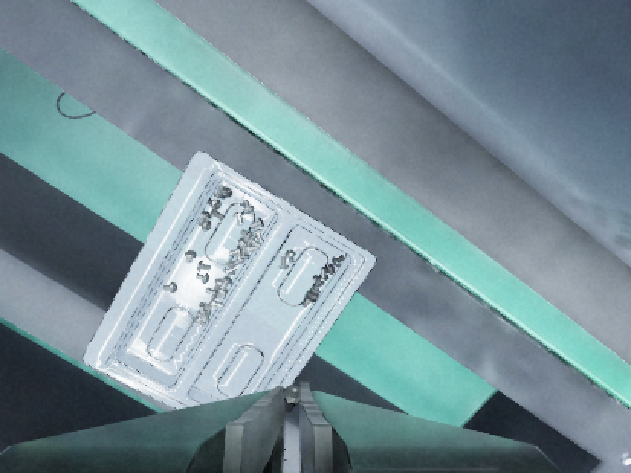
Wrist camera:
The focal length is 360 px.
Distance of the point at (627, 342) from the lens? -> 9.3 inches
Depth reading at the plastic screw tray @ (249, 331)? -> 8.9 inches
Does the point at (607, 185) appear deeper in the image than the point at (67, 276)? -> no
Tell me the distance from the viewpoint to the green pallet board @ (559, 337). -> 9.5 inches
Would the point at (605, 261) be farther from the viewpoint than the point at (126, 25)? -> yes
